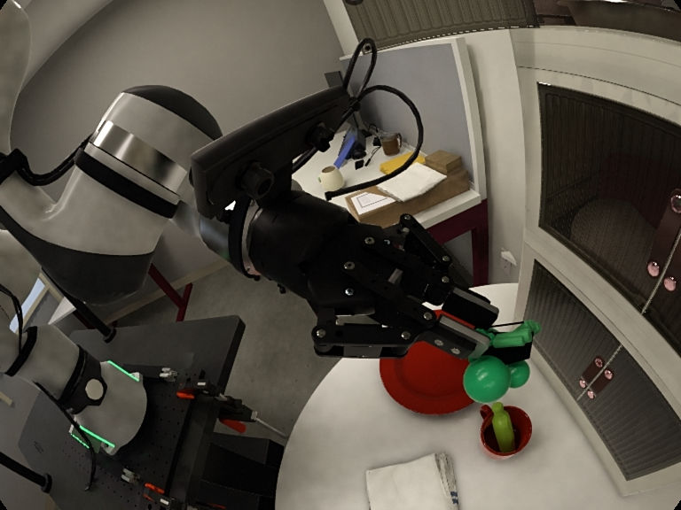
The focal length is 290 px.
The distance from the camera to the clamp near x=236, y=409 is 43.4 cm.
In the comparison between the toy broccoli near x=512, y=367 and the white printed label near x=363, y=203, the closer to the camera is the toy broccoli.
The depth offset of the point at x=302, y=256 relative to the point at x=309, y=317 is -166.4 cm.
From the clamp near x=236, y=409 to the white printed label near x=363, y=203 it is 77.2 cm.
